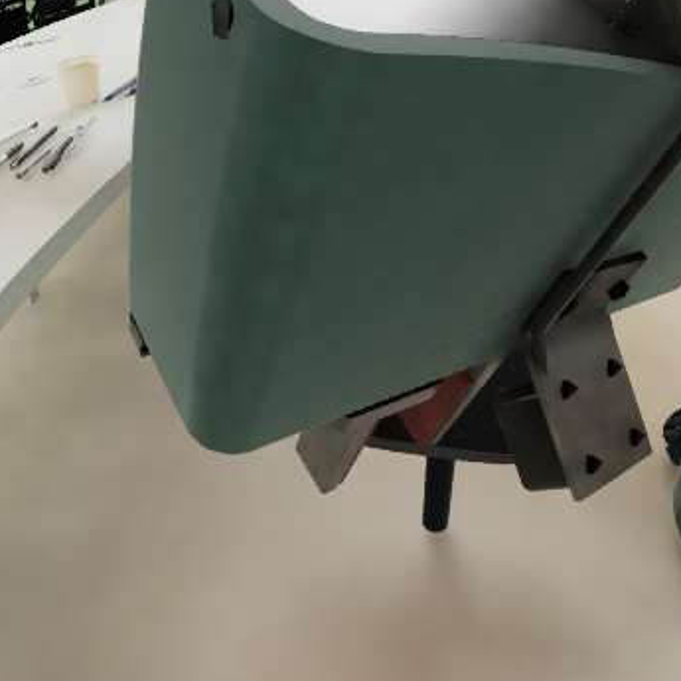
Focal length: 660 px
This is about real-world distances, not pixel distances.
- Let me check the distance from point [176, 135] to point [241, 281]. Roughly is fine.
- ~2 cm.
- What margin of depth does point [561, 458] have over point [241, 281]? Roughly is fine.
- ~5 cm.
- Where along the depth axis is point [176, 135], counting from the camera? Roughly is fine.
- ~7 cm.
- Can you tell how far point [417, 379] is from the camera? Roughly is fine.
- ~12 cm.
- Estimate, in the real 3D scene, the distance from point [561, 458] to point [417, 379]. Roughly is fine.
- ~3 cm.
